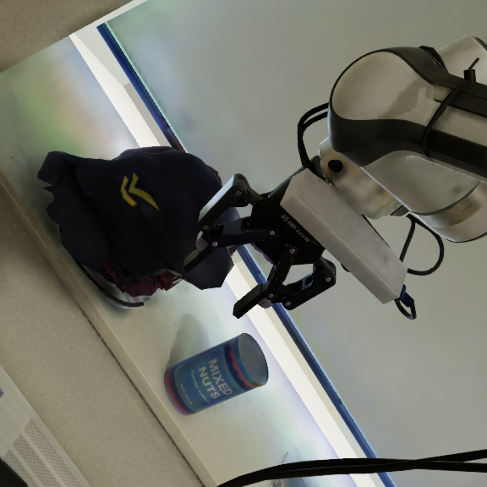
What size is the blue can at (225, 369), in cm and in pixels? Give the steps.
Actual size ~ 13.6 cm
Edge pixels: (167, 394), (264, 354)
Size in pixels = sqrt((264 - 167)**2 + (394 - 354)**2) = 105 px
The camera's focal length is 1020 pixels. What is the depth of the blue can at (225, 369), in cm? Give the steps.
Depth = focal length * actual size / size in pixels = 1020 * 13.6 / 105 = 132.1 cm
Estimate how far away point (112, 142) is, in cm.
147.1
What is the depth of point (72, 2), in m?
1.111
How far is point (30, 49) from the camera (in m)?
1.137
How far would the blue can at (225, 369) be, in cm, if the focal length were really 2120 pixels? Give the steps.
Depth = focal length * actual size / size in pixels = 2120 * 13.6 / 105 = 274.6 cm
